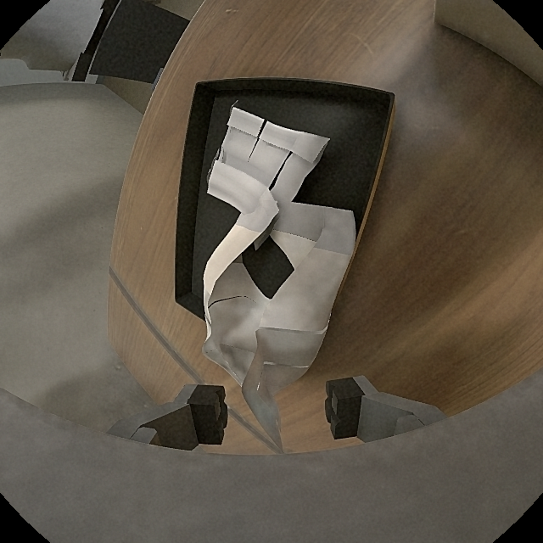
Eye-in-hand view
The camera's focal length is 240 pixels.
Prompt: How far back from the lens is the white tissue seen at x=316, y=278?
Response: 3.6 inches

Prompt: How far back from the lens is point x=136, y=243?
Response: 8.8 inches

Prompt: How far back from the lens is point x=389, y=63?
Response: 3.1 inches

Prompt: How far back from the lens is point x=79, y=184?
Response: 24.2 inches

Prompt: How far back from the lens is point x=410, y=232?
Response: 4.2 inches

